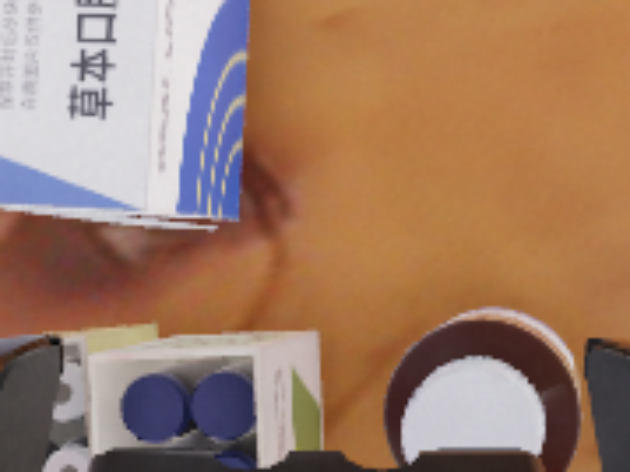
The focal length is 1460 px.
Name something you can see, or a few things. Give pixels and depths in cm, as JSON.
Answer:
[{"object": "white box", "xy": [135, 26], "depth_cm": 31.1}]

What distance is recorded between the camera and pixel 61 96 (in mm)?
314

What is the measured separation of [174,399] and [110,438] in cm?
1.7

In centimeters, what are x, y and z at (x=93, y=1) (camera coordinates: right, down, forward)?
(-4.8, -5.0, 31.3)

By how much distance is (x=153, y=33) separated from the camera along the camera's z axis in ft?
1.018

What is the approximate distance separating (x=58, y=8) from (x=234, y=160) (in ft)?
0.276

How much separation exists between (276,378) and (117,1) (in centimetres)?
9.2

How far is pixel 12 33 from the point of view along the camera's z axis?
1.037ft

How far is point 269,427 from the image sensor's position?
1.063 ft

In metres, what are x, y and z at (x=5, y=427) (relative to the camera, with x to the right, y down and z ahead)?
(-0.034, 0.021, 0.161)

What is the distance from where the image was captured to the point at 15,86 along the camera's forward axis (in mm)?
316

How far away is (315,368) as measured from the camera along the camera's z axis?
38.3cm

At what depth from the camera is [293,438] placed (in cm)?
35.0

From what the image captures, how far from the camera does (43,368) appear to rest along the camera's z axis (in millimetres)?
182

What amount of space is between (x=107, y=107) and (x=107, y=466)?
20.8 centimetres
